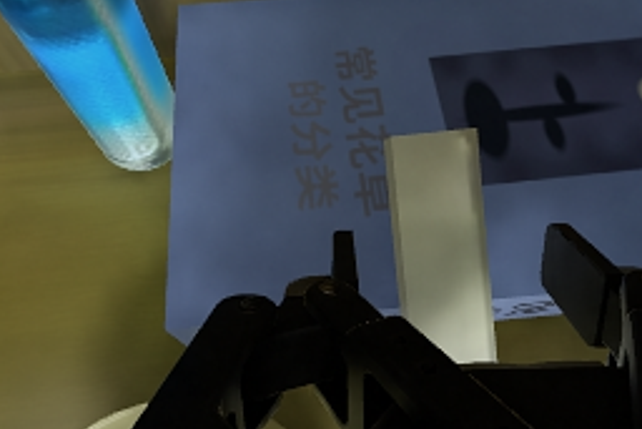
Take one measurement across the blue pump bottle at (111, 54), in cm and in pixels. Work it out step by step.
Physical size ≈ 4.2 cm
Opposite edges: (50, 81), (150, 38)
Size in the image = √((150 − 50)² + (81 − 38)²) = 109 px
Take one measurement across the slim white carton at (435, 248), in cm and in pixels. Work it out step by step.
Physical size ≈ 3.1 cm
Opposite edges: (394, 252), (485, 244)
Size in the image = √((485 − 394)² + (252 − 244)²) = 91 px
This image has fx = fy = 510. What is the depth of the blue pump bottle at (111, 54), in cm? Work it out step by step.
Distance = focal length × physical size / size in the image = 510 × 4.2 / 109 = 19.7 cm
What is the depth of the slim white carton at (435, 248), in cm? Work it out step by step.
Distance = focal length × physical size / size in the image = 510 × 3.1 / 91 = 17.4 cm
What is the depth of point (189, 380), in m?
0.091
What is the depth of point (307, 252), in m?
0.204
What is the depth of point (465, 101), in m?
0.235
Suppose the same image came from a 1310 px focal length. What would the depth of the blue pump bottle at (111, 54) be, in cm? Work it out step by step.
Distance = focal length × physical size / size in the image = 1310 × 4.2 / 109 = 50.5 cm
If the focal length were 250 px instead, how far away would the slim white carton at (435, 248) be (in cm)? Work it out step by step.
Distance = focal length × physical size / size in the image = 250 × 3.1 / 91 = 8.5 cm
